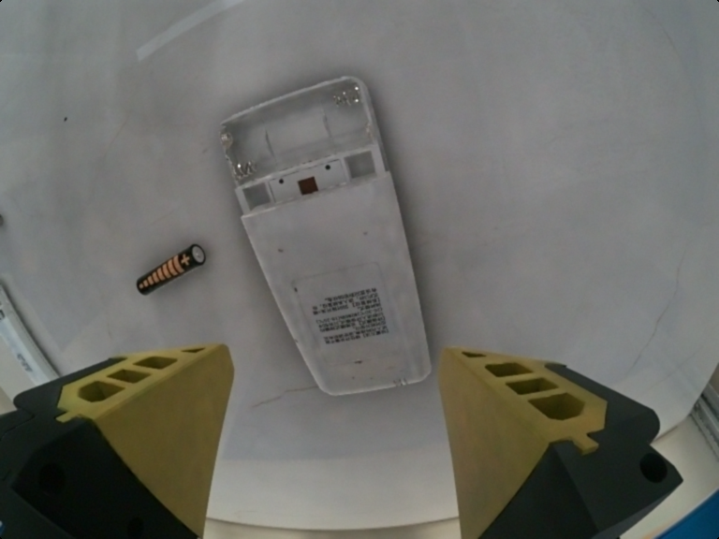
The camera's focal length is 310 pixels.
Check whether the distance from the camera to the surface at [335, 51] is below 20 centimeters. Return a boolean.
true
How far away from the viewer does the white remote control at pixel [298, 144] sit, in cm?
Estimated at 9.9 centimeters.
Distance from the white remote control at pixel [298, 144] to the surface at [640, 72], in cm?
roughly 15.9 centimeters
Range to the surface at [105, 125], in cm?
Somewhere near 9.7 centimeters.
